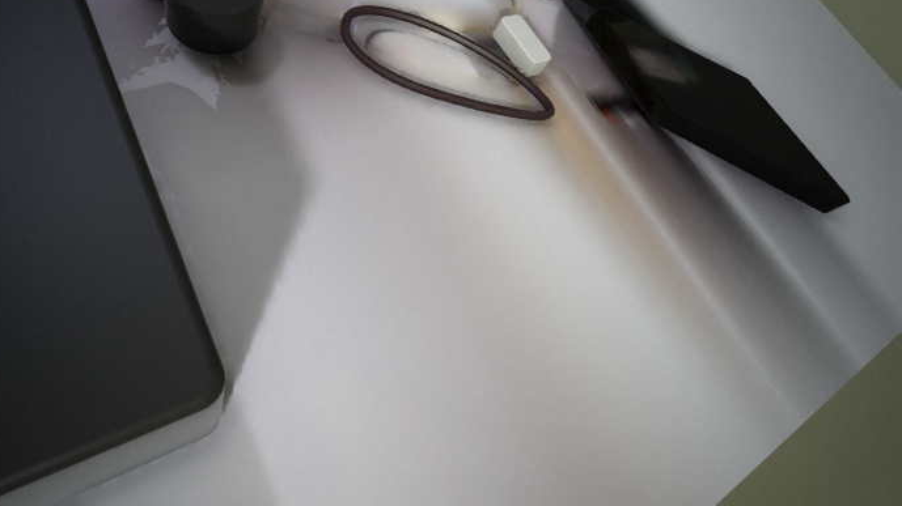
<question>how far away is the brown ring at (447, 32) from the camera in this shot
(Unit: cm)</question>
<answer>30.0</answer>
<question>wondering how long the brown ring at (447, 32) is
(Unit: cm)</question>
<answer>11.4</answer>
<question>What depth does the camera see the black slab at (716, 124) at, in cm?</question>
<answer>31.3</answer>
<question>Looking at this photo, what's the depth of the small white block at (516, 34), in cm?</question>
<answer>30.2</answer>
